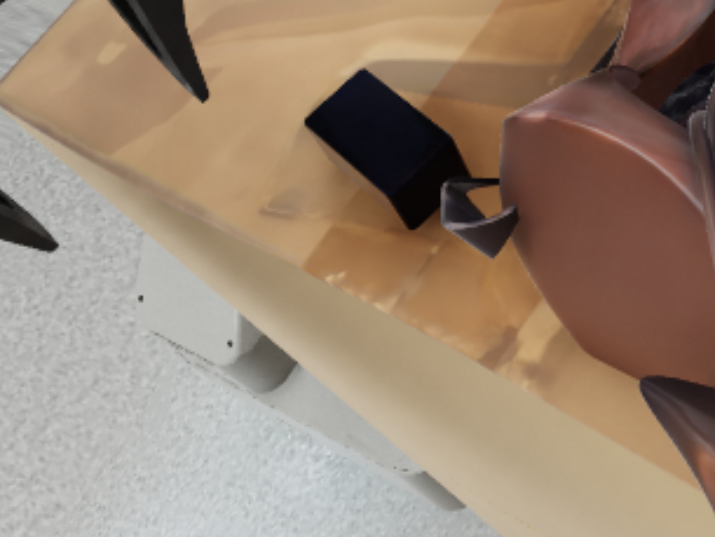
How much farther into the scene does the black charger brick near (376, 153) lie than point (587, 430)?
53mm
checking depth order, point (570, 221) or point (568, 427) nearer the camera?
Point (570, 221)
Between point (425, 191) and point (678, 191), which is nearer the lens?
Point (678, 191)
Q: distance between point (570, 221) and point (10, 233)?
151mm
